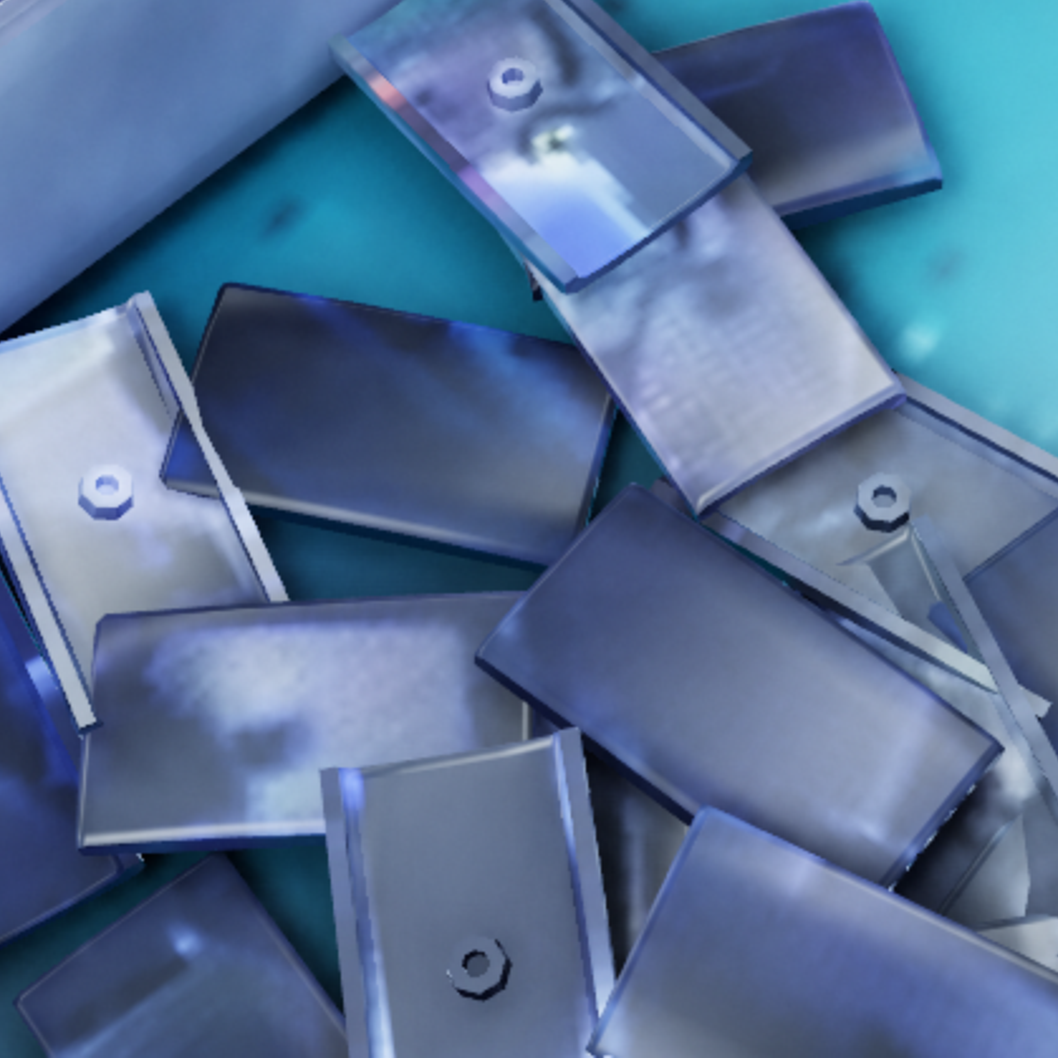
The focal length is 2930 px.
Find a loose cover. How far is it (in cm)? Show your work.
Pixel: (349, 420)
Endpoints: (192, 384), (600, 467)
Apparent size = √((600 − 192)² + (467 − 384)²) = 416 px
Physical size ≈ 2.7 cm
Depth = focal length × physical size ÷ apparent size = 2930 × 2.7 ÷ 416 = 19.0 cm
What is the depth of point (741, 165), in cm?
18.7
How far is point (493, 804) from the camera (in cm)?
17.0
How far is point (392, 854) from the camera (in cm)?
17.0
